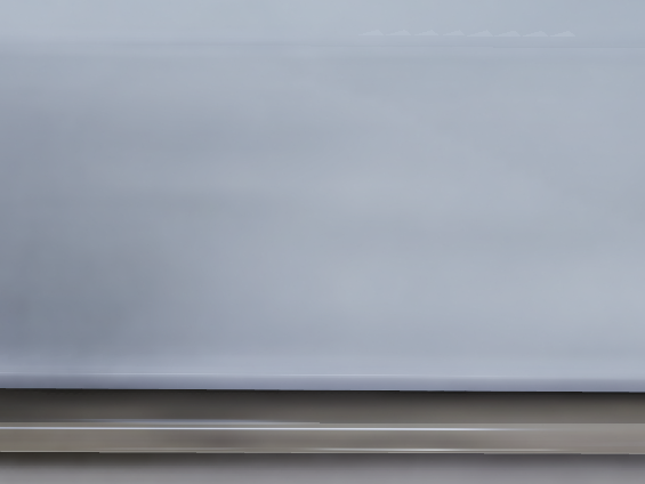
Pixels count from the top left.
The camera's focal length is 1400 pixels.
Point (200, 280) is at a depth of seventeen centimetres.
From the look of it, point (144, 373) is seventeen centimetres from the camera.
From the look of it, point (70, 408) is seventeen centimetres from the camera.
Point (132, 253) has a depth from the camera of seventeen centimetres.
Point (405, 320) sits seventeen centimetres from the camera.
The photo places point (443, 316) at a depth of seventeen centimetres.
